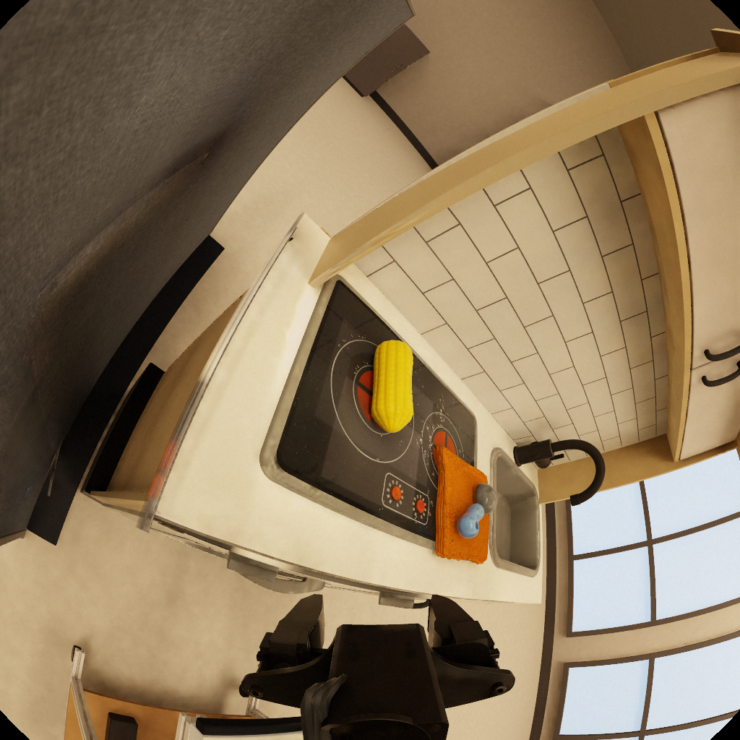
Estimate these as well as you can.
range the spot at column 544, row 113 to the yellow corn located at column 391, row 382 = 24.8 cm
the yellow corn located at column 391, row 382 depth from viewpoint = 26.6 cm
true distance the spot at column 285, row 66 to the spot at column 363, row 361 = 35.2 cm
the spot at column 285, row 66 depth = 27.9 cm
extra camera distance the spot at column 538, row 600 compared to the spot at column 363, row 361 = 17.6 cm
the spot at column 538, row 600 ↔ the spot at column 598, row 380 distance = 39.9 cm
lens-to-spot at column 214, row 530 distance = 15.3 cm
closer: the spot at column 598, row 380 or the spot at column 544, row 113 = the spot at column 544, row 113
